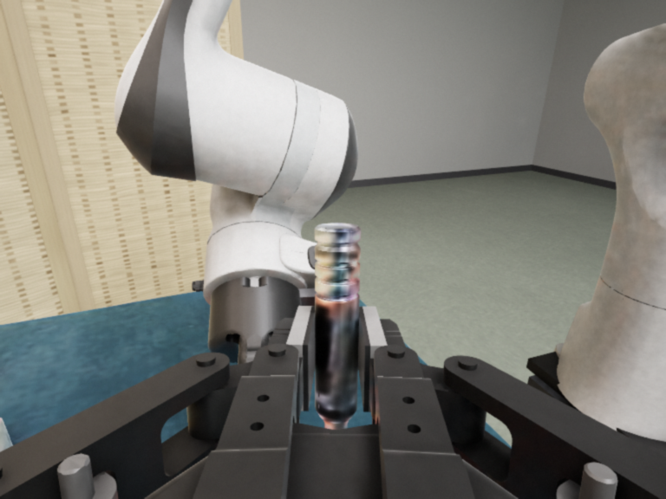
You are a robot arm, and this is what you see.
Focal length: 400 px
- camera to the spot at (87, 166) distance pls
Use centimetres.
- 94.2 centimetres.
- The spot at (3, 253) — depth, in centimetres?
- 87.7 centimetres.
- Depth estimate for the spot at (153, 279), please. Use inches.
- 43.9 inches.
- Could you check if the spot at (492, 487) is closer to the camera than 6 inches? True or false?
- True.
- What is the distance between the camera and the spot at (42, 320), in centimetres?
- 61.4 centimetres.
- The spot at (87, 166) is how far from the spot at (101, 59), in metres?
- 0.241 metres.
